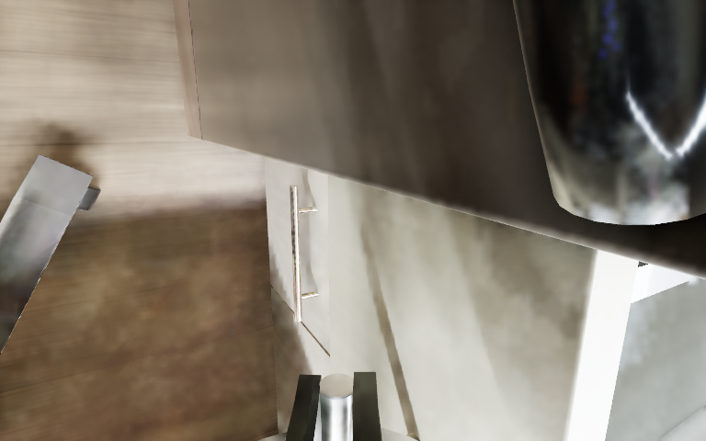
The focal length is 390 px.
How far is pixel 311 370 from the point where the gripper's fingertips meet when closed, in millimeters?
568

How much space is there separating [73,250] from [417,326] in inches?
32.19

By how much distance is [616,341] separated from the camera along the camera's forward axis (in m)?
0.09

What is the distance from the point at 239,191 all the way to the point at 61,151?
12.73 inches

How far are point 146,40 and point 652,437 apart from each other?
93.1cm

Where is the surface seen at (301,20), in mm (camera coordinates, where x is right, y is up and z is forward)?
(-25, 95, 183)

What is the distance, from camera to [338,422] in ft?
0.38

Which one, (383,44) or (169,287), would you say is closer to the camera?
(383,44)

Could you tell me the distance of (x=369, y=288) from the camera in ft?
0.53

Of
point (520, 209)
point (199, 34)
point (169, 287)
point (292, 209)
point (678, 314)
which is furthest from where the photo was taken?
point (169, 287)

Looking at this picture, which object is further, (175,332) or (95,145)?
(175,332)

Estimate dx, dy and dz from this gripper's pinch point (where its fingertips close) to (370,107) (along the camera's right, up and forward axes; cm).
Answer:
(1.1, 9.9, 0.9)

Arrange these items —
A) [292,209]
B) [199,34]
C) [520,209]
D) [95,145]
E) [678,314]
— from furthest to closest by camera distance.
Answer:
[95,145] > [292,209] > [199,34] > [678,314] > [520,209]

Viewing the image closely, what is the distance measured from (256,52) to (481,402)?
240 millimetres

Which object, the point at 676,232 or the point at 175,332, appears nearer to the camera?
the point at 676,232

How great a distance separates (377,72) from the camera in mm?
130

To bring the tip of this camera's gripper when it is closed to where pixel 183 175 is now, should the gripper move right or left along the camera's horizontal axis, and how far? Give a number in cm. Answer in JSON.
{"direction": "left", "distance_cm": 34.5}

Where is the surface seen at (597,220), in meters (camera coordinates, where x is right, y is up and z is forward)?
(0.040, 0.000, 0.063)

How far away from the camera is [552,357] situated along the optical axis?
0.289 feet

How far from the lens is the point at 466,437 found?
11.7 cm

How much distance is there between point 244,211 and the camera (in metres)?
0.87

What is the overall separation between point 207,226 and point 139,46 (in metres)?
0.37

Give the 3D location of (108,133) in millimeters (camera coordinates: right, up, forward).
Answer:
(-458, 162, 720)

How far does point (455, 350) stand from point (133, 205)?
2.629ft

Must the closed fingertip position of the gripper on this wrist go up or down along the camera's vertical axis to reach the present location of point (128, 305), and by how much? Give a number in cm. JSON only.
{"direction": "down", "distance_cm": 11.7}

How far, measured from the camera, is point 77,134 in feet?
2.29

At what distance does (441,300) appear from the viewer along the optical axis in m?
0.12
